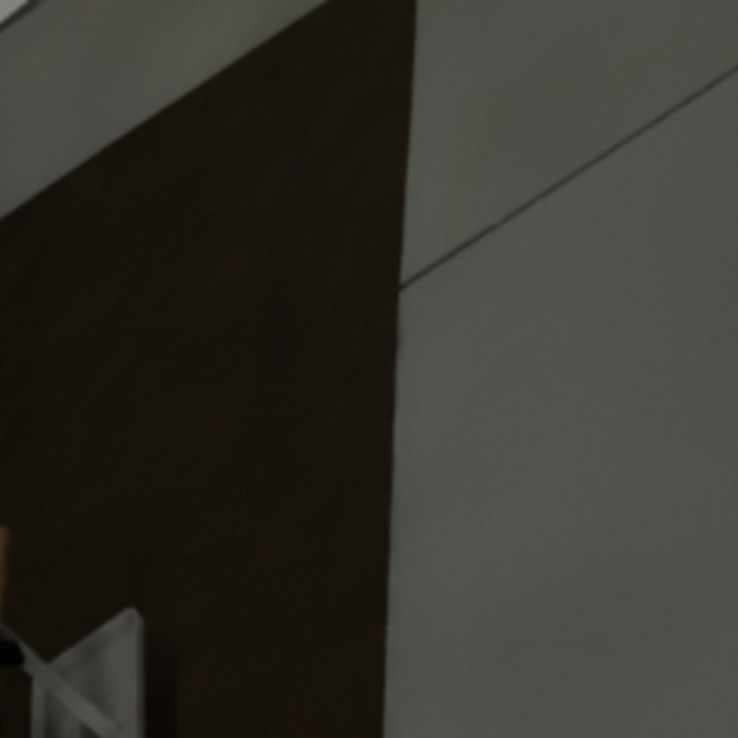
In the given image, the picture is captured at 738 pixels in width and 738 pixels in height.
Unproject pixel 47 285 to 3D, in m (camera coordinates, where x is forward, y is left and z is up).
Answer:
(4.249, 0.279, 0.073)

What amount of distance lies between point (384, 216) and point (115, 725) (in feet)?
1.751

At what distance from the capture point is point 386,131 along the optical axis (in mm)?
4010

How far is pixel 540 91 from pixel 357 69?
11.02 inches

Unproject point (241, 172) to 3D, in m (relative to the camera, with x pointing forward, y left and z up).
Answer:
(4.137, 0.108, 0.166)

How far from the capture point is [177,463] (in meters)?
3.894

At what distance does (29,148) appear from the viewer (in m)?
4.450

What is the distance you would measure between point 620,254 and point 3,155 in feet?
3.252

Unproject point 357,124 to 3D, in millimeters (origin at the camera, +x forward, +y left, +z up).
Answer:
(4051, 9, 202)

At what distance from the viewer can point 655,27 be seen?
3816 millimetres

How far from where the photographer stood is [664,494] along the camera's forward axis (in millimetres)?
3408

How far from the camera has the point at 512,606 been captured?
3.450 m

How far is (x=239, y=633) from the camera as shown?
12.050 ft

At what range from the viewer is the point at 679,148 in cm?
367.8

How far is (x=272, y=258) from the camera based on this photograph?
4002mm

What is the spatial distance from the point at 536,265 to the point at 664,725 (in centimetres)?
57.2
